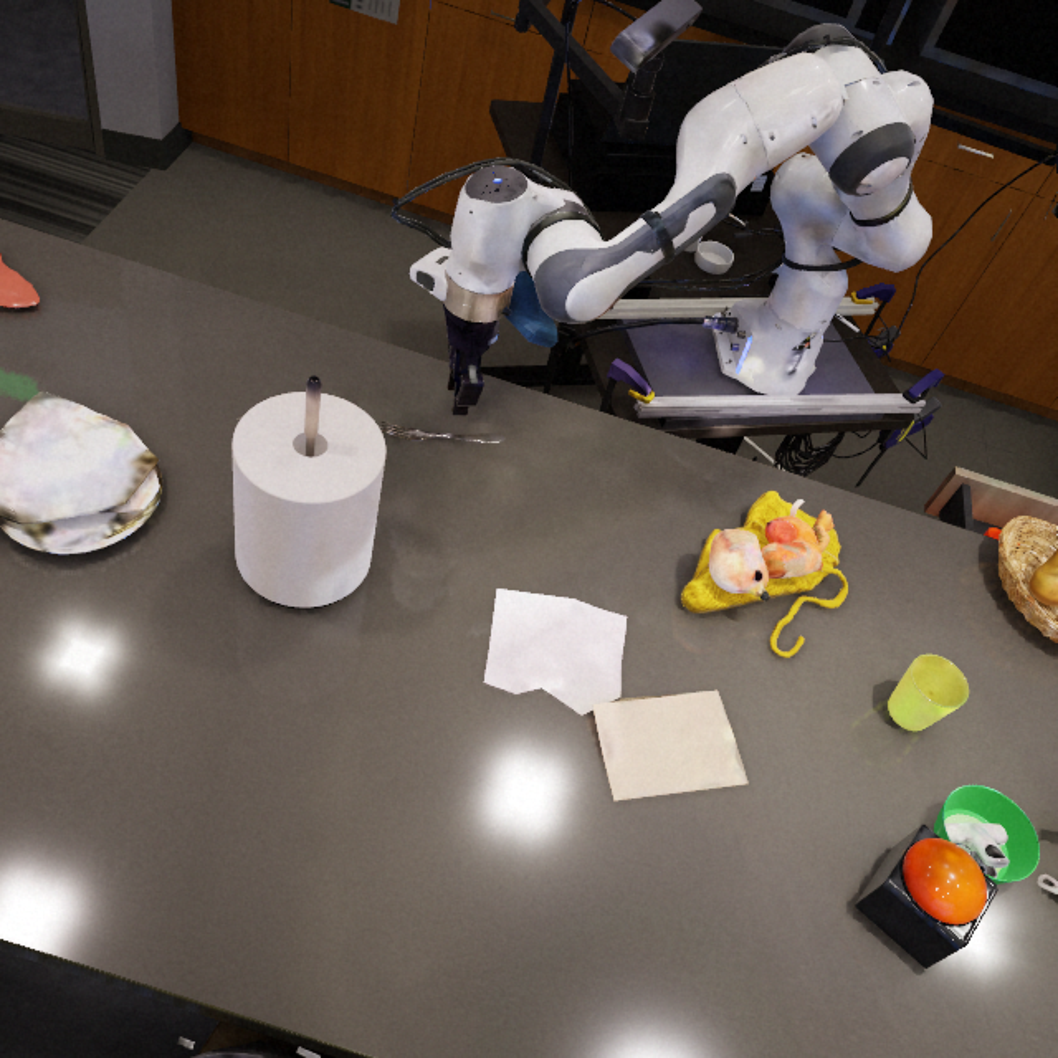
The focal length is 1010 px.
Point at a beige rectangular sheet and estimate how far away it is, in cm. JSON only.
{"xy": [638, 766], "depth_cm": 120.2}
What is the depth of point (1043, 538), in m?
1.547
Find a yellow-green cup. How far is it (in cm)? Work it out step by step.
Pixel: (929, 680)
Edges: (897, 723), (955, 665)
Size in the image = sqrt((955 - 897)^2 + (723 - 665)^2) = 82 px
Physical size: about 10.4 cm
Depth = focal length * physical size / size in the image = 1010 * 10.4 / 82 = 128.1 cm
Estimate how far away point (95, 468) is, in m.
1.271
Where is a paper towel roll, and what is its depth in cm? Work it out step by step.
Pixel: (328, 523)
Edges: (233, 499), (378, 499)
Size in the image = 378 - 233 = 145 px
Physical size: about 16.2 cm
Depth = focal length * physical size / size in the image = 1010 * 16.2 / 145 = 112.8 cm
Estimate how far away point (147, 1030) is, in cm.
173.0
